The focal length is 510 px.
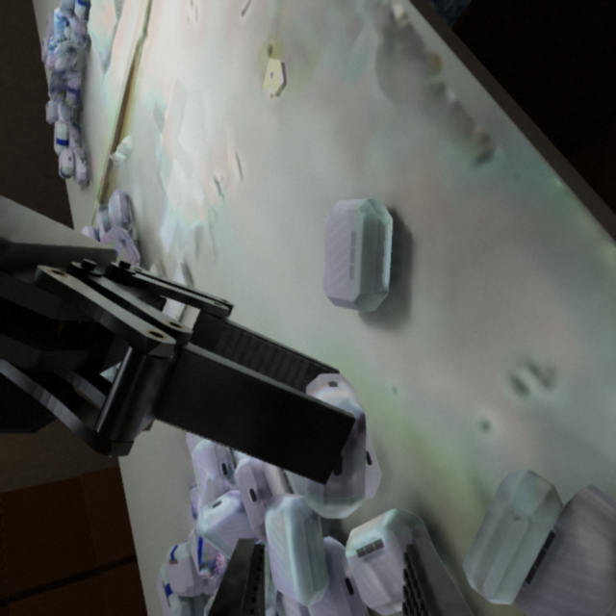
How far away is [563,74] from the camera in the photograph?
29.09 inches

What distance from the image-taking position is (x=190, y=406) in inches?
6.00

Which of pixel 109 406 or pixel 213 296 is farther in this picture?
pixel 213 296

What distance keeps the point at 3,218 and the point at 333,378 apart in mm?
133

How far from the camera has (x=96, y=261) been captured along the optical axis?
21.2 cm

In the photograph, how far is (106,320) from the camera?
0.440 feet

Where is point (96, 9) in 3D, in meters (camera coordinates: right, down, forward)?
(-0.293, -0.415, 0.704)

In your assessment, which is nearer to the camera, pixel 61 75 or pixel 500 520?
pixel 500 520

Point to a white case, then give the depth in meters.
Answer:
(304, 566), 0.283 meters

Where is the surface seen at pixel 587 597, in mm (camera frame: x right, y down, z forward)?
(93, 96, 168)

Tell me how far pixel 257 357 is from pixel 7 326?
0.322ft

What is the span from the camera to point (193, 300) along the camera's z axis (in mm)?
218

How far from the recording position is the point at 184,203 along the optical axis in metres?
0.506

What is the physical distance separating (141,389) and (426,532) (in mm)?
179

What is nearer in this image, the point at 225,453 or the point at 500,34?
the point at 225,453

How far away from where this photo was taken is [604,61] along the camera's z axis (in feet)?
2.430

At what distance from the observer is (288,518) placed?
289 millimetres

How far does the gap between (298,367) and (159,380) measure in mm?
97
